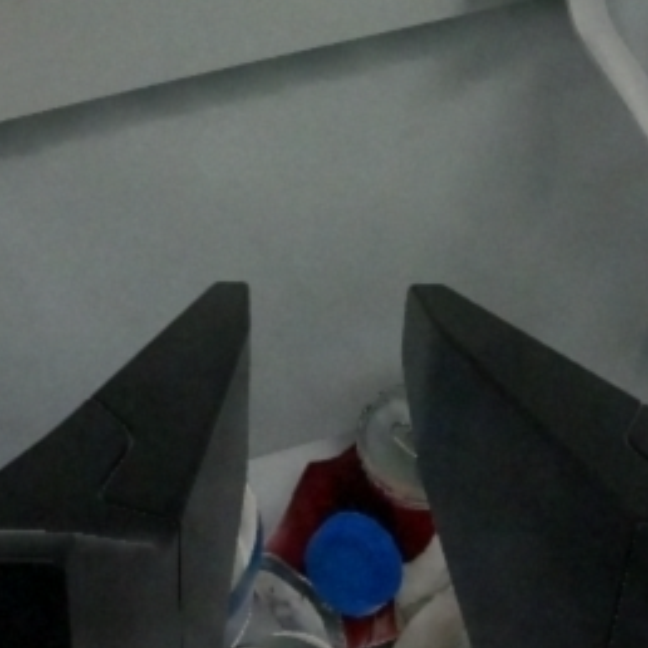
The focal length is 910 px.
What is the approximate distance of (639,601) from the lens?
0.060 metres

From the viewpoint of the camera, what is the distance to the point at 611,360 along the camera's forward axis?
0.316 meters

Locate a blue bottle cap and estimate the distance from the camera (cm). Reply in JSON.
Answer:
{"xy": [372, 566], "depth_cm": 40.8}

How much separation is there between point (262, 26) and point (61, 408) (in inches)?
7.64

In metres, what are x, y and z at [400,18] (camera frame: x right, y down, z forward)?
(0.018, -0.069, 0.203)

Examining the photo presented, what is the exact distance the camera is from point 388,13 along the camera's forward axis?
0.656 feet

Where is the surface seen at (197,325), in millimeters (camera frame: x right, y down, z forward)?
(-12, 0, 89)

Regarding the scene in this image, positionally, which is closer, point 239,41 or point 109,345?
point 239,41

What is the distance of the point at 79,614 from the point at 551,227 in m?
0.297

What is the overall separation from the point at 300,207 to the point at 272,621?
0.239 meters

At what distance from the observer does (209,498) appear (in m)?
0.070

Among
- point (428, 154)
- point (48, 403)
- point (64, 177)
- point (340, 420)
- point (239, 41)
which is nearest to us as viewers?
point (239, 41)

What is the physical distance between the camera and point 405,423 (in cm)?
41.7

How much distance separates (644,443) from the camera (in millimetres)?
70

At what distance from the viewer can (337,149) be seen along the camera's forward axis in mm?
251

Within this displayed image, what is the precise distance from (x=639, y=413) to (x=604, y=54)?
14.9cm

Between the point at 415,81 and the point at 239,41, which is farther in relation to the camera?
the point at 415,81

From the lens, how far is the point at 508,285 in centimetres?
35.5
